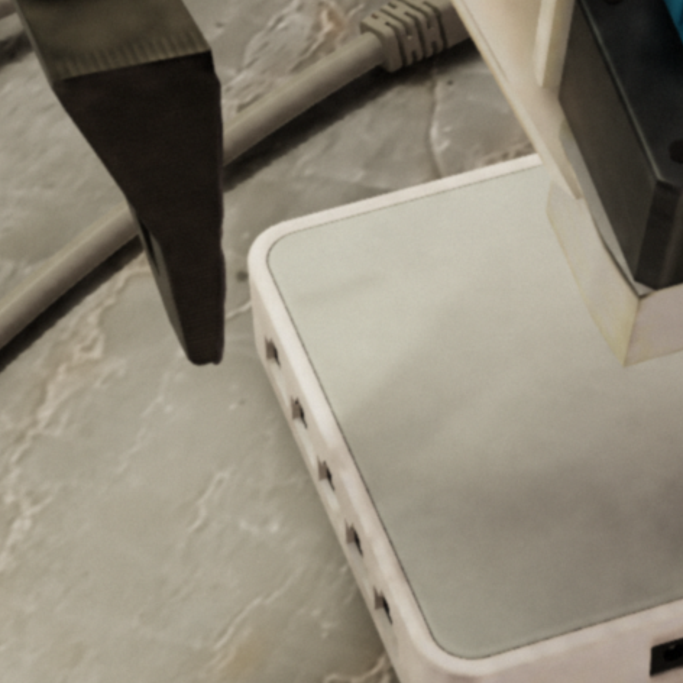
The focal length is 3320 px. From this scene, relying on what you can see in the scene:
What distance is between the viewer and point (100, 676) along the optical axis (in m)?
0.536

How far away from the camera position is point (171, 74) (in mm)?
445

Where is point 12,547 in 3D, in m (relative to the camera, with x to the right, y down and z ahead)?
(-0.055, 0.034, 0.555)

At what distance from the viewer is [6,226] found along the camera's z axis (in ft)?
1.982

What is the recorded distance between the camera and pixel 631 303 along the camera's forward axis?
400 millimetres

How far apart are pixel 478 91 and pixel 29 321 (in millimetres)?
98

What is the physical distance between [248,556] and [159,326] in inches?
2.14

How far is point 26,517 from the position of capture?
559mm

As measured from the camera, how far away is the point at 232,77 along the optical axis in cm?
62.8

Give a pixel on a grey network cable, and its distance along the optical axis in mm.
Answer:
(413, 36), 621 mm

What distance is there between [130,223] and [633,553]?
0.125 metres

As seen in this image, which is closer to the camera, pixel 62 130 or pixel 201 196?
pixel 201 196

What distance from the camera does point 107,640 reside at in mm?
541

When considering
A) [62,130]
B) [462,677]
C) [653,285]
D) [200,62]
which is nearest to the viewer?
[653,285]

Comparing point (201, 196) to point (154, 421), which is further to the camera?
point (154, 421)

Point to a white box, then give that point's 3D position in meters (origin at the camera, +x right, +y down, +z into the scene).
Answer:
[515,544], at (0.027, 0.032, 0.522)

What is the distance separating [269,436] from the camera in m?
0.568

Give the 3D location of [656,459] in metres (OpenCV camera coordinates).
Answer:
(0.050, 0.019, 0.533)

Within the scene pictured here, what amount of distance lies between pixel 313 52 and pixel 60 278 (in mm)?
76
